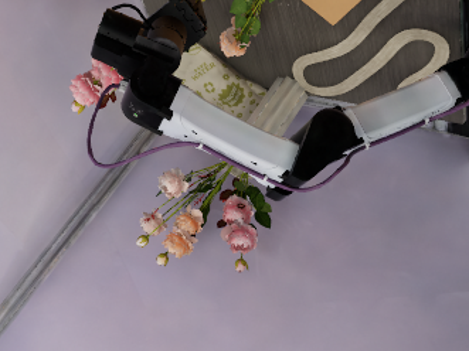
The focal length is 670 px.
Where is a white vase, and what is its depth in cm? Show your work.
Pixel: (271, 106)
Edges: (264, 96), (294, 116)
Apparent size = sqrt((294 - 264)**2 + (116 - 96)**2) = 36 px
True size ~ 7.7 cm
Depth = focal length * true size / apparent size = 670 * 7.7 / 36 = 143.3 cm
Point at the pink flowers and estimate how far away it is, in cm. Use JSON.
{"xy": [241, 207], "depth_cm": 123.1}
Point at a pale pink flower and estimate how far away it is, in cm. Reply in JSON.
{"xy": [152, 225], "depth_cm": 133.2}
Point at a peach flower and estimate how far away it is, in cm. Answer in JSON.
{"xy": [238, 37], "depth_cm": 131.9}
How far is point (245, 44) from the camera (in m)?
1.312
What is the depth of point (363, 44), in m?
1.245
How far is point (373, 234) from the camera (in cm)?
127.8
